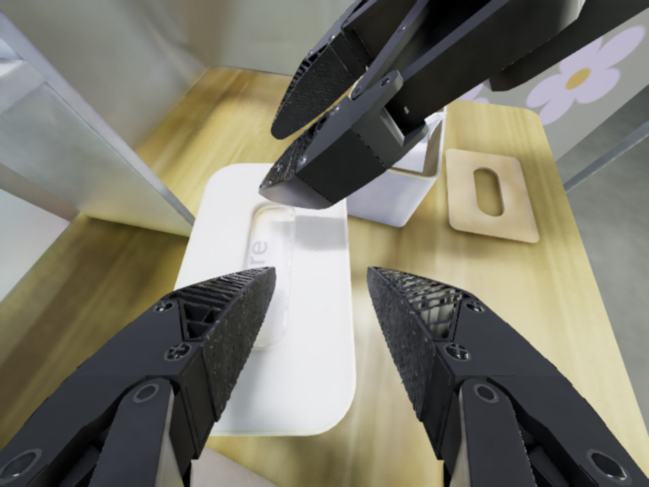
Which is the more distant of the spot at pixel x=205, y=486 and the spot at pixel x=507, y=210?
the spot at pixel x=507, y=210
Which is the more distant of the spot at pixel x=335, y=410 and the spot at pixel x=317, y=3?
the spot at pixel x=317, y=3
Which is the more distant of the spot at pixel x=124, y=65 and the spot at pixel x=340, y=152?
the spot at pixel x=124, y=65
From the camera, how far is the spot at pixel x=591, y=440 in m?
0.036 m
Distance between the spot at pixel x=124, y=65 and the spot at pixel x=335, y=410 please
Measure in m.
0.455 m
